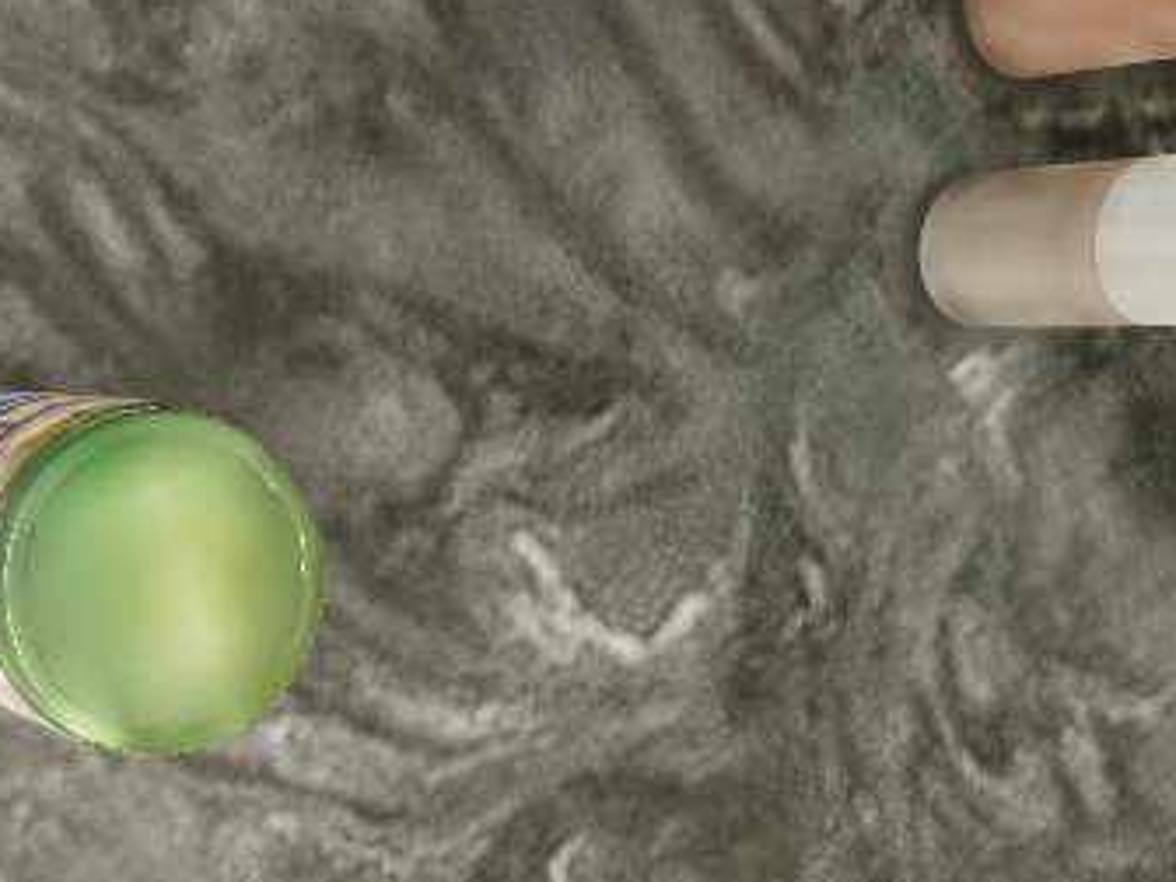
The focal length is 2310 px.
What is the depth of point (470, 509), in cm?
68.2
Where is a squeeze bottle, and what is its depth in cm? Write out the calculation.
Pixel: (1107, 239)
Edge pixels: (1127, 157), (1127, 324)
Span in pixels = 324 - 157 = 167 px
Real span ≈ 4.8 cm
Depth = focal length * real span / span in pixels = 2310 * 4.8 / 167 = 66.4 cm
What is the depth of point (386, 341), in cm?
66.0
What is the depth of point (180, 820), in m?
0.654
